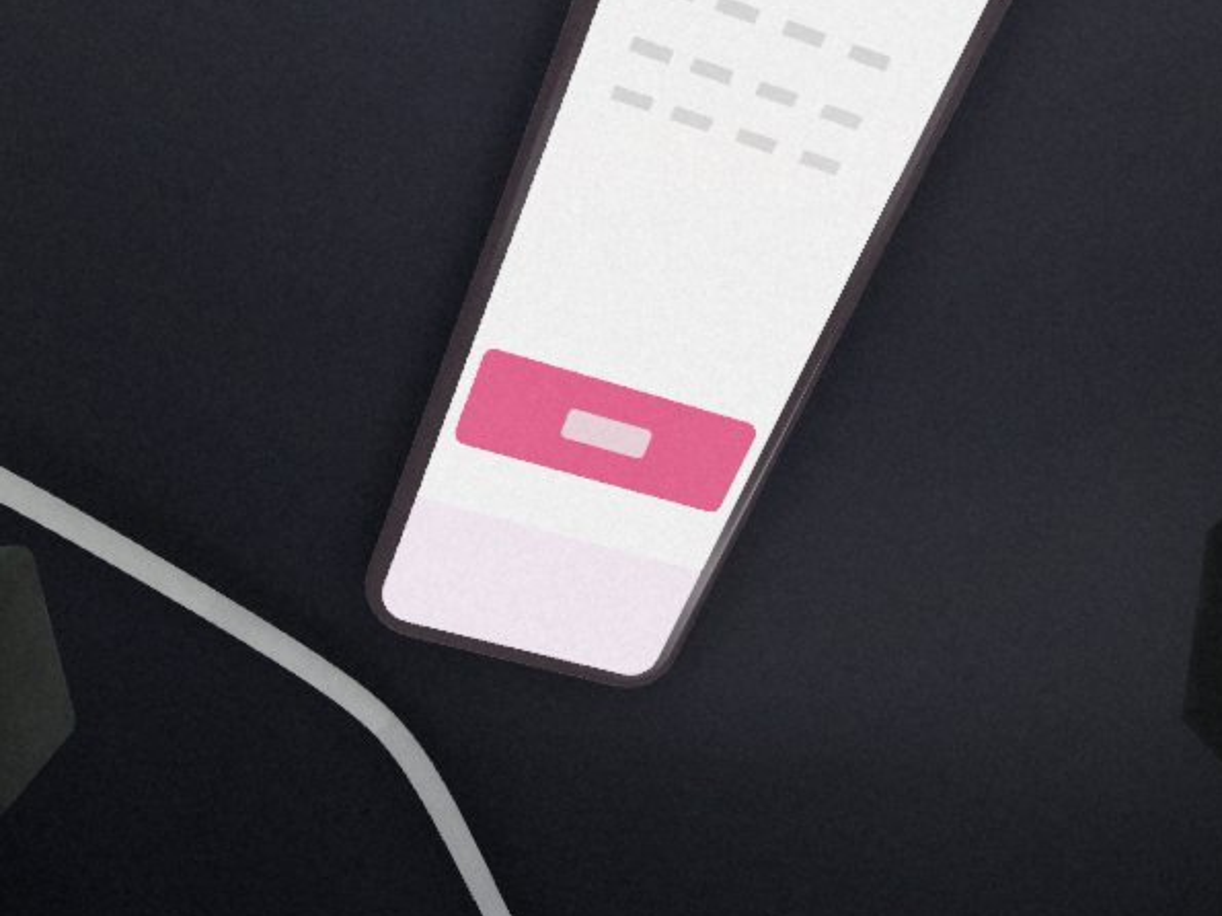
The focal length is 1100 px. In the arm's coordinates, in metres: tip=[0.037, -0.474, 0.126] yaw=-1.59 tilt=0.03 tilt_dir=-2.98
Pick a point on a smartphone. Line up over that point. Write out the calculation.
Smartphone: pixel (623, 461)
Going straight down, the gripper lands at: (610, 317)
Offset right in the image ≈ 0.001 m
Offset up in the image ≈ -0.024 m
Image right, in the arm's axes = (cos(yaw), sin(yaw)) = (cos(-1.59), sin(-1.59)) = (-0.019, -1.000)
Image up, in the arm's axes = (-sin(yaw), cos(yaw)) = (1.000, -0.019)
Move = offset right · image right + offset up · image up = 0.001 · (-0.019, -1.000) + (-0.024) · (1.000, -0.019) = (-0.024, -0.001) m
New position = tip + move = (0.037, -0.474) + (-0.024, -0.001) = (0.013, -0.475) m
Distance to move = √((-0.024)² + (-0.001)²) = 0.024 m
Lined up already (within 0.02 m)? 0.024 ≥ 0.02, so no
